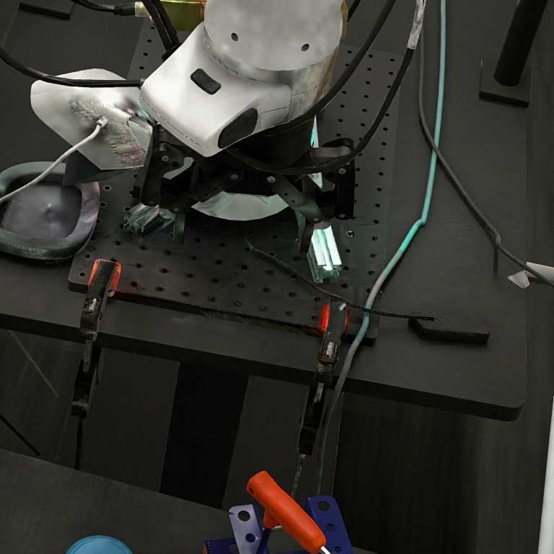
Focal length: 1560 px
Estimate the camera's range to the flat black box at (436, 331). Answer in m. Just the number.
1.52

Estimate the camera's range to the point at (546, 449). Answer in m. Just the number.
2.77

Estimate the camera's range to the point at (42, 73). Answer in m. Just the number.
1.02

